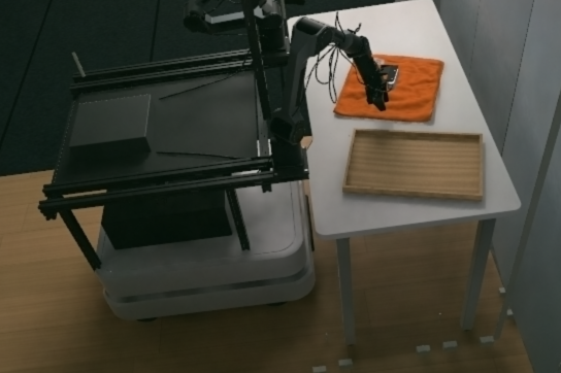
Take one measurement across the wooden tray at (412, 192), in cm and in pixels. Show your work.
True size ≈ 39.4 cm
Endpoints: (344, 188), (479, 196)
Size in the image = √((479 − 344)² + (196 − 188)²) = 135 px
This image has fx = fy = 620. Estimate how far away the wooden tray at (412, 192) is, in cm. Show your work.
Distance = focal length × true size / size in the image = 620 × 39.4 / 135 = 180.9 cm
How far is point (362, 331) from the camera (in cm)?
242.7
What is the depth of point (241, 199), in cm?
246.9
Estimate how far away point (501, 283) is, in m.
2.497
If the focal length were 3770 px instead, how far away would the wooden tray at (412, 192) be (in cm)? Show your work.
Distance = focal length × true size / size in the image = 3770 × 39.4 / 135 = 1100.3 cm
